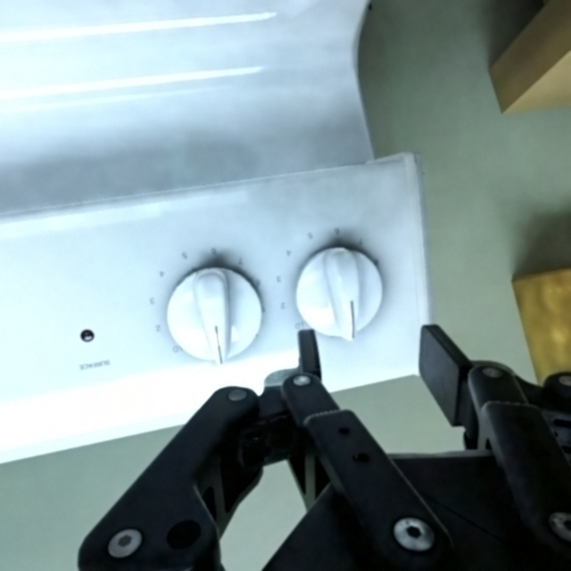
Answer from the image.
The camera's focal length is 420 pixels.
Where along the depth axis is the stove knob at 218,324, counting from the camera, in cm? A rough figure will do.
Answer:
The camera is 21 cm from the stove knob at 218,324.
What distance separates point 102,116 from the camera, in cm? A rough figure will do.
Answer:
29 cm or so.
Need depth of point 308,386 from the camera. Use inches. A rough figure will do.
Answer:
I'd estimate 5 in.
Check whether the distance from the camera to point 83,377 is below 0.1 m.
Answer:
no
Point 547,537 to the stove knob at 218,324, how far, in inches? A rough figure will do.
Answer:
roughly 7 in
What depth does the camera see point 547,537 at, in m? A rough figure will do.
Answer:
The camera is 0.06 m from point 547,537.
